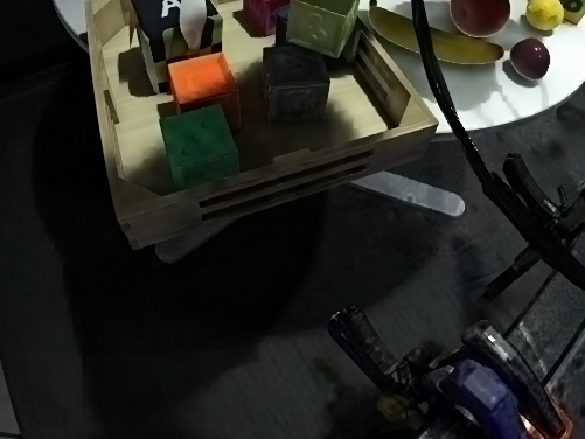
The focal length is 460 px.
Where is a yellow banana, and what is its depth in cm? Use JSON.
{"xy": [479, 54], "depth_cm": 50.7}
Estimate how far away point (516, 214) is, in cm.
16.4
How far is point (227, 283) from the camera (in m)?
1.098
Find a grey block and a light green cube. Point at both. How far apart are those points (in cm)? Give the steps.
Grey block: pixel (304, 90), depth: about 41.0 cm
Light green cube: pixel (320, 4), depth: about 39.0 cm
Offset across the image: about 7.7 cm
Depth offset = 41.0 - 39.0 = 2.0 cm
Straight-line distance = sqrt(offset across the image^2 + depth offset^2) = sqrt(7.7^2 + 2.0^2) = 8.0 cm
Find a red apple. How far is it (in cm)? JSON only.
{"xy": [476, 1], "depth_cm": 51.0}
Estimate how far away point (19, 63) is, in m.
1.345
